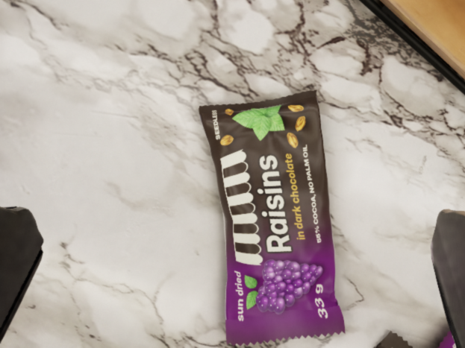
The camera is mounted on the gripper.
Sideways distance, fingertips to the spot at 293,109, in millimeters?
That's 14 millimeters to the right.
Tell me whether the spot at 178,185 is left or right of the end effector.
The spot at 178,185? left.
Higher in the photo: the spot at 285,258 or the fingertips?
The fingertips are higher in the photo.
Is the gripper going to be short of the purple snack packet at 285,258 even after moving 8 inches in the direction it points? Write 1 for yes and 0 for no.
0
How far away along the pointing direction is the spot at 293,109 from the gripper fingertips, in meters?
About 0.142 meters along the axis.
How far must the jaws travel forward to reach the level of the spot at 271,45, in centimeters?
17.4 centimeters more.
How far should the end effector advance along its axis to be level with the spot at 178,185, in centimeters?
12.3 centimeters more.
